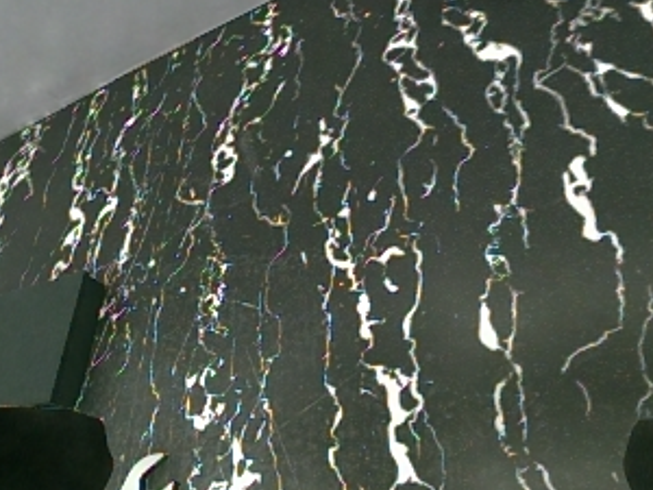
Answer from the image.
Q: So how far away from us is the spot at pixel [536, 488] in this picture (mm)? Return JSON.
A: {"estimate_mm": 220}
Q: Which object has the greater depth, the spot at pixel [183, 109] or the spot at pixel [580, 160]? Return JSON.
A: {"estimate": "spot at pixel [183, 109]"}
Q: Where along the depth axis is the spot at pixel [273, 199], counting from the camera (mm)? Return JSON.
A: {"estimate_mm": 396}
Q: Tell me: the spot at pixel [53, 155] or the spot at pixel [501, 101], which is nearer the camera? Return JSON.
A: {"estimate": "spot at pixel [501, 101]"}
Q: If you measured straight from the spot at pixel [273, 199] to the spot at pixel [580, 160] with a ruler, what would you get (mm)? Return JSON.
A: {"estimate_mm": 205}
Q: Distance from the spot at pixel [53, 155] to the spot at pixel [536, 488] (mm)? Return JSON.
A: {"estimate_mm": 572}
Q: the depth at the spot at pixel [109, 247] (mm)? Return JSON.
A: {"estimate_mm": 469}
Q: Length of the straight line joining the spot at pixel [109, 247] and the spot at pixel [501, 101] (mm)? Return JSON.
A: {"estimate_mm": 331}
